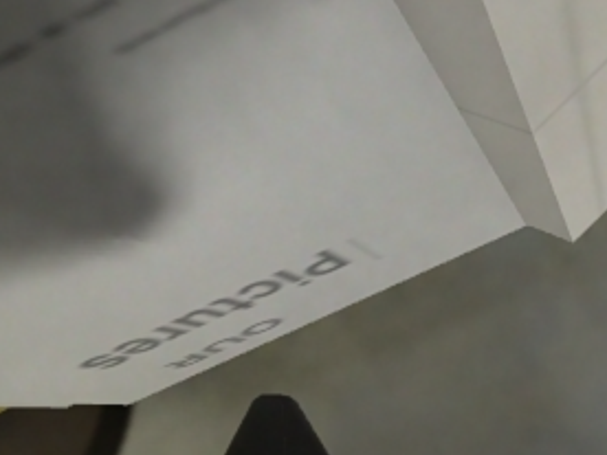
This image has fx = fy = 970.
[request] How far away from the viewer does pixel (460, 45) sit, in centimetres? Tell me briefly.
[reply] The camera is 10.1 cm from pixel (460, 45).
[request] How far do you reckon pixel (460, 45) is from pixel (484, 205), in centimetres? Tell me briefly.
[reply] About 8.8 cm, straight-line.
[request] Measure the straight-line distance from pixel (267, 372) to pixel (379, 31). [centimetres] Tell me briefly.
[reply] approx 17.7 cm
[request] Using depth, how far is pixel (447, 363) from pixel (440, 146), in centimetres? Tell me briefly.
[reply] Approximately 12.9 cm.
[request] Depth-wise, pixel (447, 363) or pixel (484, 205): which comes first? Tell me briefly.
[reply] Pretty sure it's pixel (484, 205).
